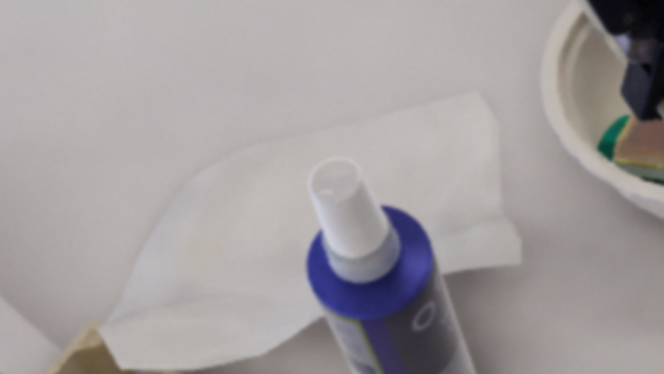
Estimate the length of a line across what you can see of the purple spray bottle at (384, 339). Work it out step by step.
True size: about 4.9 cm
Edge pixels: (344, 357), (452, 311)
Size in the image = sqrt((452 - 344)^2 + (357 - 311)^2) = 117 px
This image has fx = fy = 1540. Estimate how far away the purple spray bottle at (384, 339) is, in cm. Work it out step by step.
Distance from the camera = focal length * true size / size in the image = 1540 * 4.9 / 117 = 64.5 cm
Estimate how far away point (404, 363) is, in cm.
62.6
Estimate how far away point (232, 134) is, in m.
0.832
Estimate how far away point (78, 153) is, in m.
0.853
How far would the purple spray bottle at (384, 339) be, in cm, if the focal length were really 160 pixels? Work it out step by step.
Distance from the camera = focal length * true size / size in the image = 160 * 4.9 / 117 = 6.7 cm
